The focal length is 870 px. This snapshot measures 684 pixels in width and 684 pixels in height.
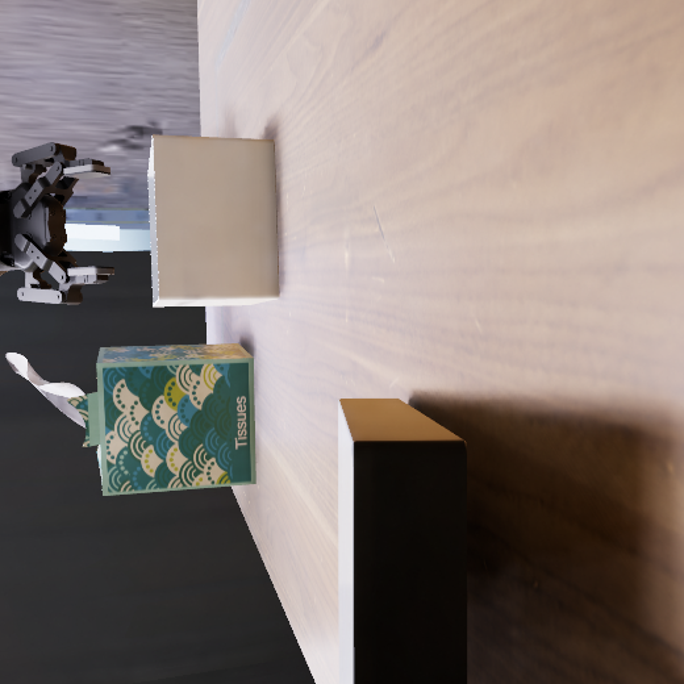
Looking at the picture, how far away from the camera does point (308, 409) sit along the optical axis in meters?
0.529

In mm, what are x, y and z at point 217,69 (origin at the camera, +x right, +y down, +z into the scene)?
(-132, -292, 959)

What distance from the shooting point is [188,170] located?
1.964 feet

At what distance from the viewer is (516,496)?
0.239 m

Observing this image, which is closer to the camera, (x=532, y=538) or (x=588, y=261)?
(x=588, y=261)

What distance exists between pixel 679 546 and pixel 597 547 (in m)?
0.032

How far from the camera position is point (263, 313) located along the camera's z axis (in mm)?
695

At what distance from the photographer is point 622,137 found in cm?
18.2

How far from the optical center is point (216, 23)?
3.137 ft

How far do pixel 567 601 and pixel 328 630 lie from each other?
0.307 meters

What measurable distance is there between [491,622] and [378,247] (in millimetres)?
168

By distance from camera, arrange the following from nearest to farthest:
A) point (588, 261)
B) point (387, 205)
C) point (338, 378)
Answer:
point (588, 261), point (387, 205), point (338, 378)

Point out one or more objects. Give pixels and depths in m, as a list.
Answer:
- tissue box (130, 417): 0.736 m
- white tissue (20, 362): 0.760 m

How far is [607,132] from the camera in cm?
18.8

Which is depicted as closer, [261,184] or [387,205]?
[387,205]

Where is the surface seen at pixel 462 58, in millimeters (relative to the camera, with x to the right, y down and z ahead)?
(37, -87, 270)

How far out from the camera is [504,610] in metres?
0.250

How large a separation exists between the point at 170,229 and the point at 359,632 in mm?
459
